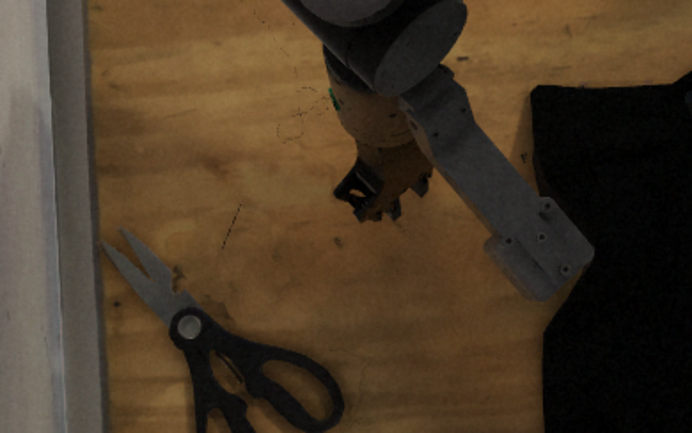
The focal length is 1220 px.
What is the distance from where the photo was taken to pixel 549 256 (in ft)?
2.133

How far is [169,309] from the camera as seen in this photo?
852 mm

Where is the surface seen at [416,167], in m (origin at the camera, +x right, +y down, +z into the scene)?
(0.044, -0.031, 0.766)

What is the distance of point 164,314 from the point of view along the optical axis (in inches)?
33.53

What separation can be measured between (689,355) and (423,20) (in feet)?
1.224

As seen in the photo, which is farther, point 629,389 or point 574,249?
point 629,389

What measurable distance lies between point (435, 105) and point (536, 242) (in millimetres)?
94

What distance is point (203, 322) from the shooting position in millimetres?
846

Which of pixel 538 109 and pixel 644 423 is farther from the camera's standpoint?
pixel 538 109

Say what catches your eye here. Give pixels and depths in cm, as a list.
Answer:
- black handled scissors [169,304]: 85.3 cm

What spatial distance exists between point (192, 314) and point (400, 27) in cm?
35.7

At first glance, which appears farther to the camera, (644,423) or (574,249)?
(644,423)

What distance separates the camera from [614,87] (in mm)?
879

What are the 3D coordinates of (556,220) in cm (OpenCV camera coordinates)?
(11.2, 0.2, 65.4)

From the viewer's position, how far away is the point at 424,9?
1.818 ft

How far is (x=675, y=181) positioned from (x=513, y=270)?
0.793 ft

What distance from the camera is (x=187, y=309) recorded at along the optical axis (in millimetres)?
849

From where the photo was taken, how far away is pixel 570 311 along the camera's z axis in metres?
0.820
